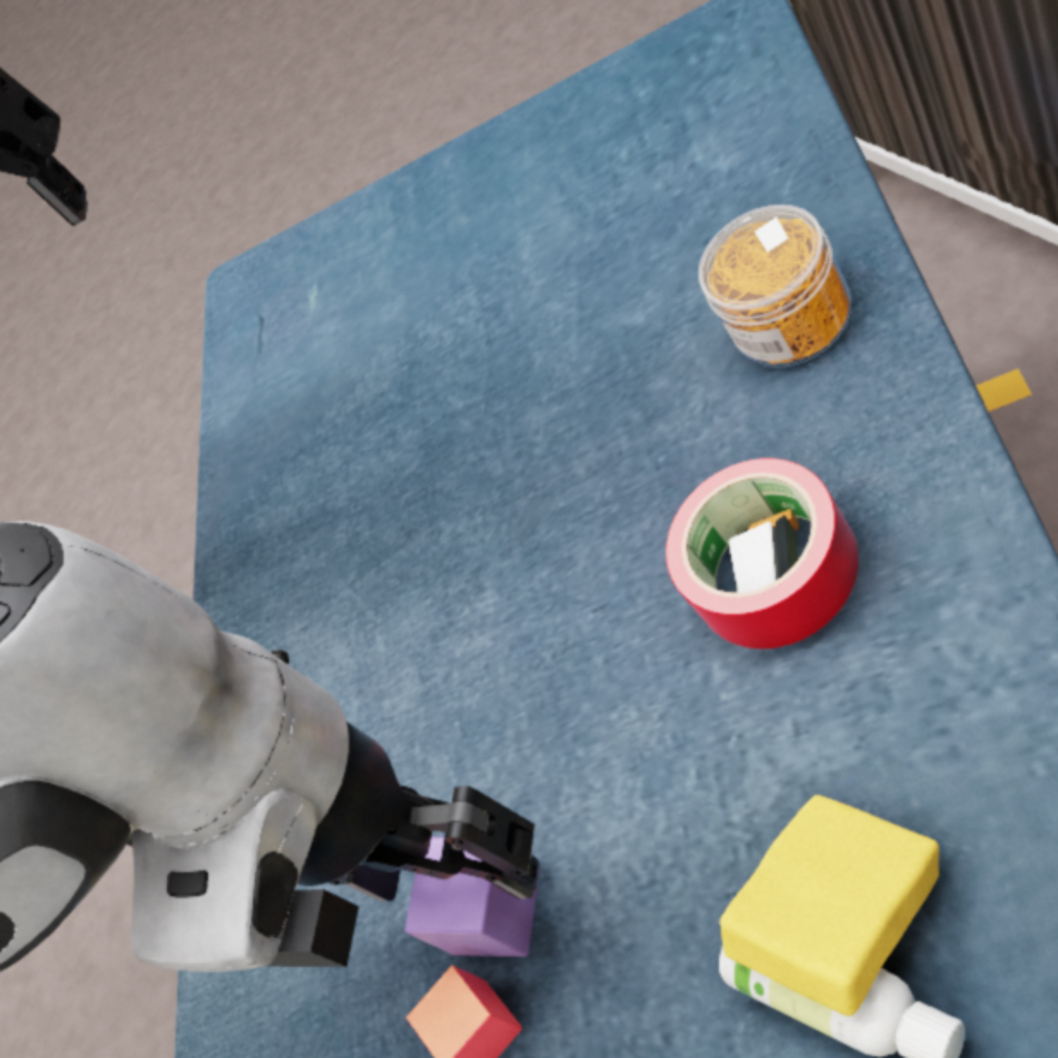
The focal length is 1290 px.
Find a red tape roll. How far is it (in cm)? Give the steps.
Position in the image: (699, 525)
Endpoints: (707, 478), (820, 629)
Span in the image = √((820 - 707)² + (629 - 478)²) = 189 px
Actual span ≈ 11.0 cm
Depth = focal length × actual span / span in the image = 1290 × 11.0 / 189 = 75.1 cm
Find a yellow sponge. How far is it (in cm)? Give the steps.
Position in the image: (838, 921)
Endpoints: (763, 857), (899, 940)
Span in the image = √((899 - 763)² + (940 - 857)²) = 159 px
Actual span ≈ 7.1 cm
Depth = focal length × actual span / span in the image = 1290 × 7.1 / 159 = 57.6 cm
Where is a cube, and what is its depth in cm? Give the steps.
Position in the image: (449, 1022)
Endpoints: (427, 992), (498, 1054)
Span in the image = √((498 - 427)² + (1054 - 992)²) = 94 px
Actual span ≈ 5.0 cm
Depth = focal length × actual span / span in the image = 1290 × 5.0 / 94 = 68.6 cm
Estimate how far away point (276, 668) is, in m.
0.538
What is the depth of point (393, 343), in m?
1.043
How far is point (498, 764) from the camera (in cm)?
78.4
